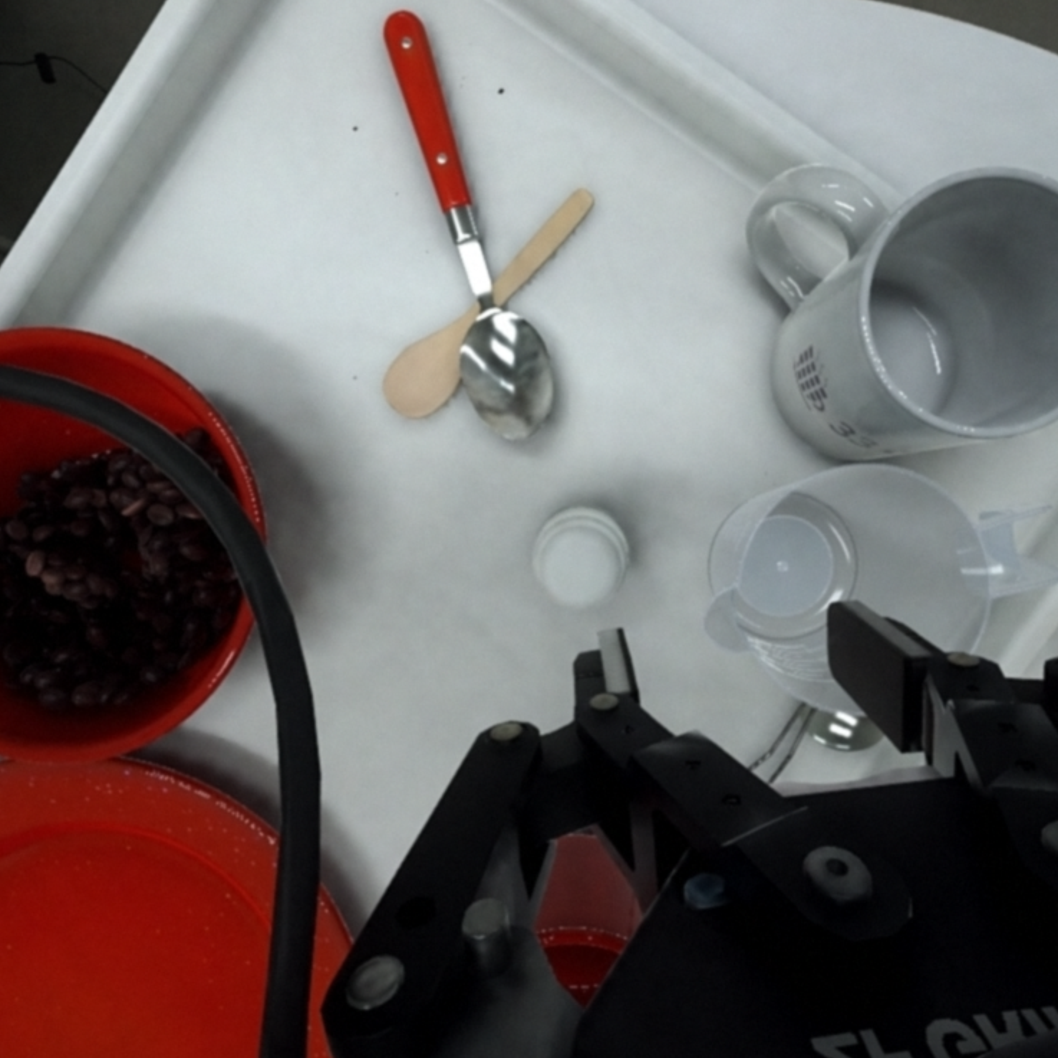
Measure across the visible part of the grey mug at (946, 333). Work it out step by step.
Physical size ≈ 7.8 cm
Endpoints: (924, 186), (964, 445)
Size in pixels = √((964 − 924)² + (445 − 186)²) = 262 px
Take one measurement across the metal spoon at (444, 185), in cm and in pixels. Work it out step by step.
Physical size ≈ 18.8 cm
Endpoints: (388, 17), (528, 437)
Size in pixels = √((528 − 388)² + (437 − 17)²) = 443 px
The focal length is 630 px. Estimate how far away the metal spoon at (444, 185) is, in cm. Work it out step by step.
Depth = focal length × physical size / size in pixels = 630 × 18.8 / 443 = 26.7 cm
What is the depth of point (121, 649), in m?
0.27
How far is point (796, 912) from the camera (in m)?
0.06
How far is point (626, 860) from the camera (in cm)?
10.8
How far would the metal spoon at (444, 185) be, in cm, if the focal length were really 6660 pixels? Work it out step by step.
Depth = focal length × physical size / size in pixels = 6660 × 18.8 / 443 = 282.6 cm
